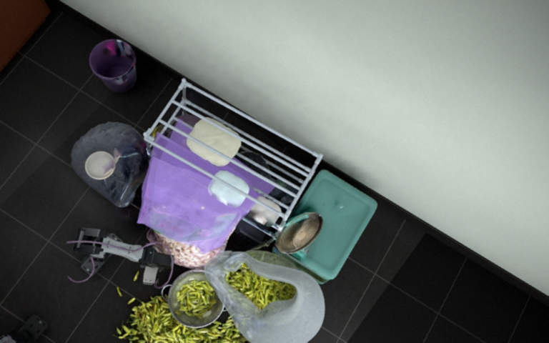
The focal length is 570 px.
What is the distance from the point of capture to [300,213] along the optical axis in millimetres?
2395

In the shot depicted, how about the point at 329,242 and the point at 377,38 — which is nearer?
the point at 377,38

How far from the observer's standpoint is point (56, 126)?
2.70 m

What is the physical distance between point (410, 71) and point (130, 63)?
1600mm

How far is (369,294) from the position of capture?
2.58 meters

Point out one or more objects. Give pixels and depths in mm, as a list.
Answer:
- round cream container [99, 170]: 2422 mm
- metal colander [176, 284]: 2487 mm
- purple bucket [109, 68]: 2798 mm
- plastic bag [289, 321]: 2305 mm
- rack [271, 239]: 2471 mm

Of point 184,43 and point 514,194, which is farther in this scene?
point 184,43

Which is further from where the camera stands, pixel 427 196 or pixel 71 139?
pixel 71 139

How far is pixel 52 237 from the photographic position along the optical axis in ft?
8.38

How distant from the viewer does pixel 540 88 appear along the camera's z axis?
4.585 feet

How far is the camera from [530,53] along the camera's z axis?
4.307 ft

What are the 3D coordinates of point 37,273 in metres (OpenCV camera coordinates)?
(-1.047, 0.450, 2.505)

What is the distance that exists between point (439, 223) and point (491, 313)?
19.64 inches

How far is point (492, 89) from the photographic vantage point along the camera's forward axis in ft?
4.93

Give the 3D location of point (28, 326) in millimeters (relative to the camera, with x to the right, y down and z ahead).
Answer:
(-1042, 655, 2400)

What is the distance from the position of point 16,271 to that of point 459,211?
1917 millimetres

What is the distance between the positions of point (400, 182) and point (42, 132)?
5.493 feet

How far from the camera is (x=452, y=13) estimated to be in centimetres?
134.1
